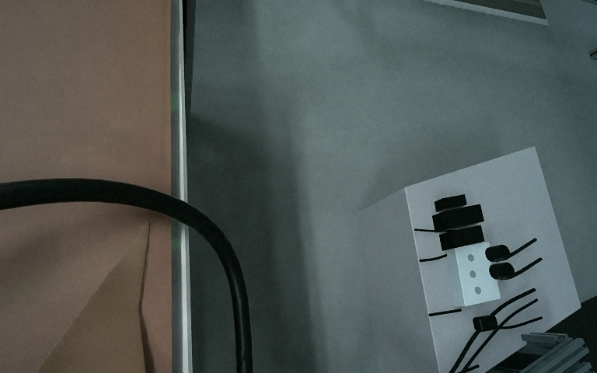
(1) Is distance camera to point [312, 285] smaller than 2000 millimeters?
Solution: yes
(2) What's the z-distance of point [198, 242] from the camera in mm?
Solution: Somewhere near 931 millimeters.
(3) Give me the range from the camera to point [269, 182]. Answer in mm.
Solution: It's roughly 1038 millimeters from the lens.
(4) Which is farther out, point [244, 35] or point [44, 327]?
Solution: Point [244, 35], by depth.
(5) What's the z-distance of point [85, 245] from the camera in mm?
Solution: 178 millimeters or so.
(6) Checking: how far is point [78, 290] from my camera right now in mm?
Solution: It's about 172 millimeters away.
